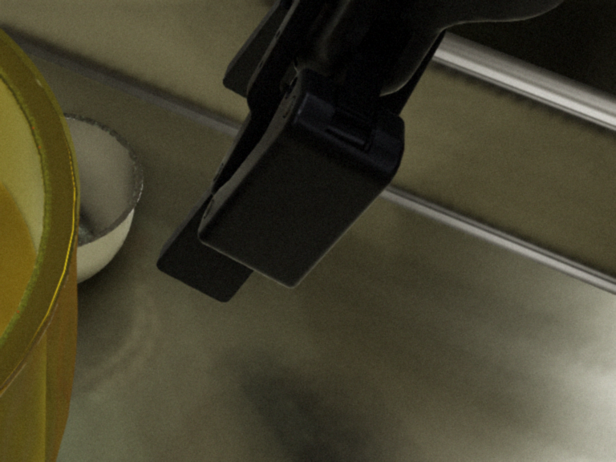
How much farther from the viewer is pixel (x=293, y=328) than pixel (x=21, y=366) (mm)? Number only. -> 174
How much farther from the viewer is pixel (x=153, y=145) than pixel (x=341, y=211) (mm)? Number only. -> 204
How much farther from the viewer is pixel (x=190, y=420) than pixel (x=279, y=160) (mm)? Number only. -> 136
